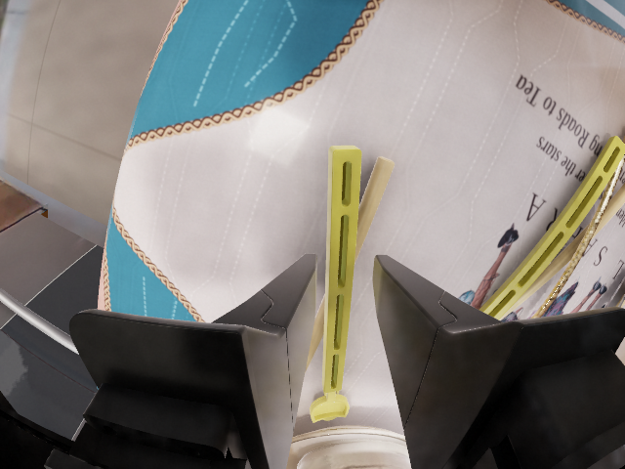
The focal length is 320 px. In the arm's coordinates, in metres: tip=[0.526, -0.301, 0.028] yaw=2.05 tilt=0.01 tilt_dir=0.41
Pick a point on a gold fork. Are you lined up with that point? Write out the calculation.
Gold fork: at (605, 201)
Going straight down, the gripper lands at: (344, 260)
Offset right in the picture ~ 0.127 m
Offset up in the picture ~ 0.026 m
Picture right, in the arm's axes = (cos(yaw), sin(yaw)) = (cos(2.05), sin(2.05)) = (-0.461, 0.887)
Picture up, in the arm's axes = (-sin(yaw), cos(yaw)) = (-0.887, -0.461)
Move = offset right * picture right + offset up * picture up = 0.127 * (-0.461, 0.887) + 0.026 * (-0.887, -0.461) = (-0.082, 0.101) m
New position = tip + move = (0.526, -0.301) + (-0.082, 0.101) = (0.444, -0.200) m
Length of the move = sqrt((-0.082)**2 + 0.101**2) = 0.130 m
Lined up (within 0.02 m)? 0.130 >= 0.02, so no
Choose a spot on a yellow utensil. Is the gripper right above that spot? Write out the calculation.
Yellow utensil: at (337, 304)
Going straight down, the gripper lands at: (344, 260)
Offset right in the picture ~ -0.002 m
Offset up in the picture ~ -0.024 m
Picture right, in the arm's axes = (cos(yaw), sin(yaw)) = (cos(2.05), sin(2.05)) = (-0.461, 0.887)
Picture up, in the arm's axes = (-sin(yaw), cos(yaw)) = (-0.887, -0.461)
Move = offset right * picture right + offset up * picture up = -0.002 * (-0.461, 0.887) + (-0.024) * (-0.887, -0.461) = (0.022, 0.009) m
New position = tip + move = (0.526, -0.301) + (0.022, 0.009) = (0.548, -0.292) m
Length of the move = sqrt(0.022**2 + 0.009**2) = 0.024 m
Lined up (within 0.02 m)? 0.024 >= 0.02, so no
